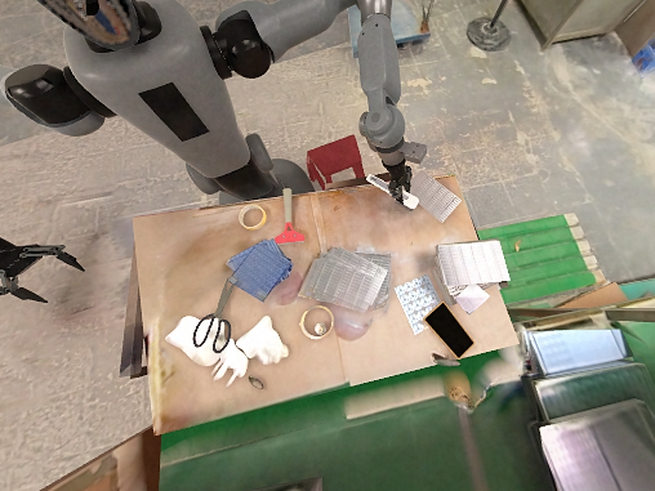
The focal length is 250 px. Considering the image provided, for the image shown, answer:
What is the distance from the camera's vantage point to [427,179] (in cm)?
86.6

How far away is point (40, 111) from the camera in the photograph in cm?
56.8

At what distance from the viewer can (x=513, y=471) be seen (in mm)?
683

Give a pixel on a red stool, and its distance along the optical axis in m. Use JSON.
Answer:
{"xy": [333, 163], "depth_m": 1.285}

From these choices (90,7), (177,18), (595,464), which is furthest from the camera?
(595,464)

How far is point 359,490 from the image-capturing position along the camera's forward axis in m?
0.726

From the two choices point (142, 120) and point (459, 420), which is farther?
point (459, 420)

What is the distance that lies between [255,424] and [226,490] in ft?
0.549

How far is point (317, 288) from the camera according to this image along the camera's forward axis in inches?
30.93

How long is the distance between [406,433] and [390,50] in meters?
1.034

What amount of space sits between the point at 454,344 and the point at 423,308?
136mm

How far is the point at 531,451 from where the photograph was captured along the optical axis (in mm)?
686

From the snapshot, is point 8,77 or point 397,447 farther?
point 397,447

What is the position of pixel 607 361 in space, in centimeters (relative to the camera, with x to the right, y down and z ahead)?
(88.5, 36.0, 66.4)

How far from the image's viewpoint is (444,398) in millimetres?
748

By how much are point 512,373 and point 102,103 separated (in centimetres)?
130.3

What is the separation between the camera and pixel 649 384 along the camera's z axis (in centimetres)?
62.8

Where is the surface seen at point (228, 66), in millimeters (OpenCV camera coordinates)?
(-221, -431, 603)
